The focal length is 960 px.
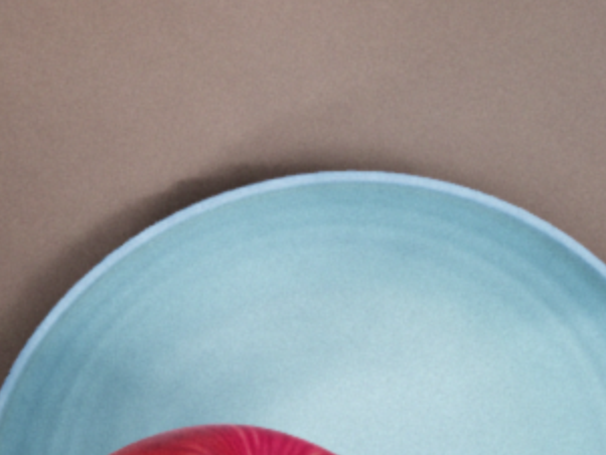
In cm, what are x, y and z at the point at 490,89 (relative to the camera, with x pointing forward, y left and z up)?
(27.3, -5.2, 3.8)

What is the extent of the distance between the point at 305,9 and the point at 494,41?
5.3 cm

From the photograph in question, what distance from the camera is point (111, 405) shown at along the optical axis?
0.268m

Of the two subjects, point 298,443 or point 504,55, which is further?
point 504,55

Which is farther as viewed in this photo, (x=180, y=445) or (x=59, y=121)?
(x=59, y=121)

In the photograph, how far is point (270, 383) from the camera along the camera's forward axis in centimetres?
27.3

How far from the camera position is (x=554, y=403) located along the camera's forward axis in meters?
0.281

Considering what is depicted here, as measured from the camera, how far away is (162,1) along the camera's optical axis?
0.261 meters

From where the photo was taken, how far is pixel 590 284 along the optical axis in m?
0.258

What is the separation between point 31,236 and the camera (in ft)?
0.870

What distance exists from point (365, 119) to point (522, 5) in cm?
5.3

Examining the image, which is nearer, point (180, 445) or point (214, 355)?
point (180, 445)

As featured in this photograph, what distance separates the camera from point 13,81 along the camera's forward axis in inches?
10.22

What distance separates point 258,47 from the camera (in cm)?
26.5

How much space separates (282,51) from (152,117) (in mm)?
40

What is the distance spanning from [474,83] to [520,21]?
0.021 meters

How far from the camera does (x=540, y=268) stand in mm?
264

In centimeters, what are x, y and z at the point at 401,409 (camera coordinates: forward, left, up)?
(27.7, -2.8, -5.2)

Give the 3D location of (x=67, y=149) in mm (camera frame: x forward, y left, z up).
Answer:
(263, 65, 22)

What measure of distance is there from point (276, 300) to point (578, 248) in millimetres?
81

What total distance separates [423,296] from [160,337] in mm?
75
